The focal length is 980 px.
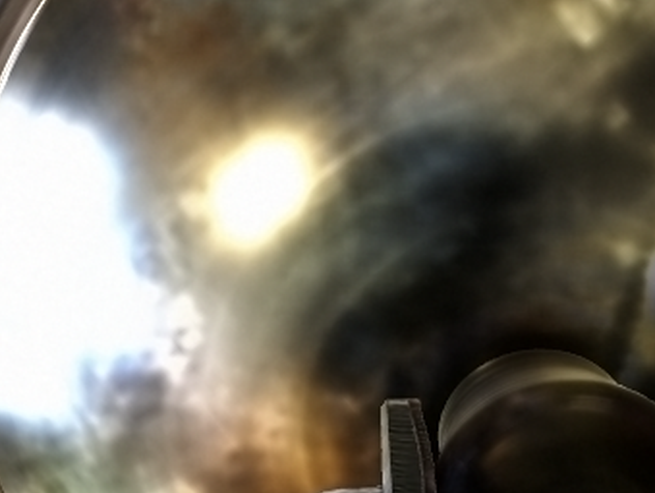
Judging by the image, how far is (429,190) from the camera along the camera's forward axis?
16.5 centimetres

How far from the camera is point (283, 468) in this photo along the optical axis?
179 millimetres

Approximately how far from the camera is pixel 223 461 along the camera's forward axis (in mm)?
181

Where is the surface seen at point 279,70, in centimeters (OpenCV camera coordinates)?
(-0.8, -3.0, 17.0)

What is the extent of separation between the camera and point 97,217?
182 mm

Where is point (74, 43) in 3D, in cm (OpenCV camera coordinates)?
(-4.8, -3.8, 18.8)

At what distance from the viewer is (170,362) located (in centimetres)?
18.0

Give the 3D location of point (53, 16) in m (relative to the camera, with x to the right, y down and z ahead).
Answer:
(-0.053, -0.044, 0.192)

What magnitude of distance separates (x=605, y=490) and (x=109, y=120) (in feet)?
0.35

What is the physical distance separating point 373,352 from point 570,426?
4.1cm

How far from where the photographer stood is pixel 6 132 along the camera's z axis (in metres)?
0.20

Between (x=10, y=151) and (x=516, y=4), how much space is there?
0.10 meters

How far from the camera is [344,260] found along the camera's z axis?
0.552 feet

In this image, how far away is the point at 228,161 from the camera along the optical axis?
17.2 cm

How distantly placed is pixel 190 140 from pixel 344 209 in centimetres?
3.1

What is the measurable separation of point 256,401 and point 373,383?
22 mm

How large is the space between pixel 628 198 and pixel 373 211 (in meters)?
0.04

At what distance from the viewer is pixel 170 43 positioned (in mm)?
177
